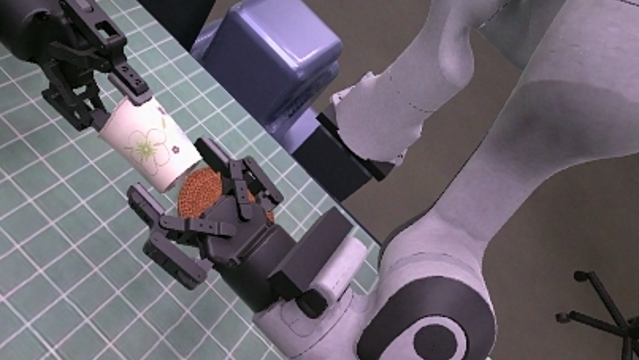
Looking at this photo, what's the depth of the white paper cup near (x=154, y=154), in cm? 41.4 cm
Looking at this photo, what's the depth of the spot at pixel (x=183, y=0), in cm? 91.6 cm
Looking at this photo, what's the depth of the spot at pixel (x=262, y=203), in cm? 48.2 cm
